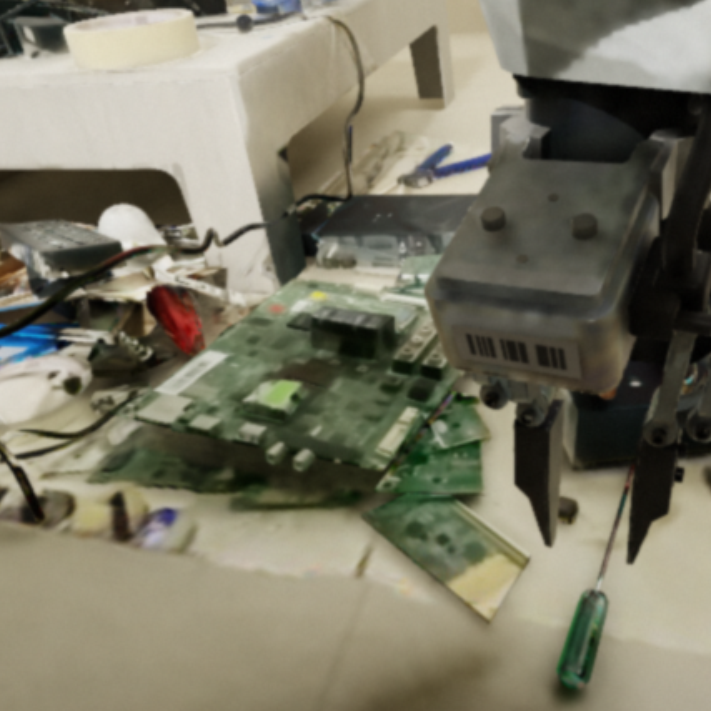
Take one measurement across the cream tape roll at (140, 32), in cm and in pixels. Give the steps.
True size ≈ 8.7 cm
Edge pixels: (70, 50), (196, 29)
Size in the image = √((196 − 70)² + (50 − 29)²) = 128 px
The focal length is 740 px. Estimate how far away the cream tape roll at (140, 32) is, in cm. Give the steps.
Depth = focal length × true size ÷ size in the image = 740 × 8.7 ÷ 128 = 50.3 cm
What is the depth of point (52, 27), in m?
0.571
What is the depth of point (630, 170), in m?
0.160
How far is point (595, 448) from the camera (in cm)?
36.9
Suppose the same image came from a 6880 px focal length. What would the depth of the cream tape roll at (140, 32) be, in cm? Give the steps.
Depth = focal length × true size ÷ size in the image = 6880 × 8.7 ÷ 128 = 467.6 cm
